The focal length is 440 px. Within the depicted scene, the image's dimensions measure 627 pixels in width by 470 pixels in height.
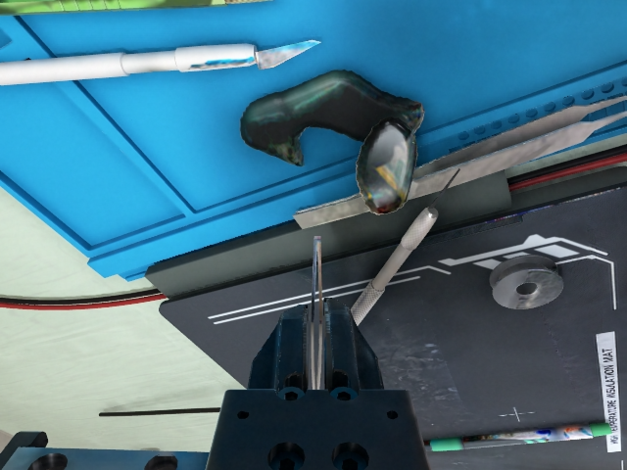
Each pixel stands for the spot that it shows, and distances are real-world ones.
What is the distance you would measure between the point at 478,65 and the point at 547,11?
0.03 metres

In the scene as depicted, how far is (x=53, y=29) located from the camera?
0.540 ft

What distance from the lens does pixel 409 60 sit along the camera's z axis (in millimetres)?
161

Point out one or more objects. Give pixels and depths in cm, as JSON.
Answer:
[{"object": "silver craft knife", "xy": [380, 284], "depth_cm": 21.2}, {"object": "grey spool", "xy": [511, 277], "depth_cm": 19.8}, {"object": "fine tweezers", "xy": [318, 247], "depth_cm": 13.7}, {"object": "steel tweezers", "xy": [536, 145], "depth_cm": 16.7}]

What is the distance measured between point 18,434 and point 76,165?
0.503 ft

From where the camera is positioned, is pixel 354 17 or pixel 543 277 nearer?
pixel 354 17

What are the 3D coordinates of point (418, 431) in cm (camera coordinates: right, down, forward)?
(1.8, 3.3, 7.5)

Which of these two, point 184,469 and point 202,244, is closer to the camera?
point 184,469

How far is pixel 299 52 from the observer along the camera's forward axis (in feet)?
0.52

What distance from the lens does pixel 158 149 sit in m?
0.20

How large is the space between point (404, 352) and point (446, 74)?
0.544ft

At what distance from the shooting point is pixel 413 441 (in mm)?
72

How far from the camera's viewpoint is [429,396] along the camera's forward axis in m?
0.30

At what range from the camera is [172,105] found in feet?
0.60

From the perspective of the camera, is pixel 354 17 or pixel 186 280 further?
pixel 186 280

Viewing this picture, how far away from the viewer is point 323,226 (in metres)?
0.21

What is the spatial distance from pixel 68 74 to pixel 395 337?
0.20m

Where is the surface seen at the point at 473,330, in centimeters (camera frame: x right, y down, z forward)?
(8.8, 5.3, 24.4)
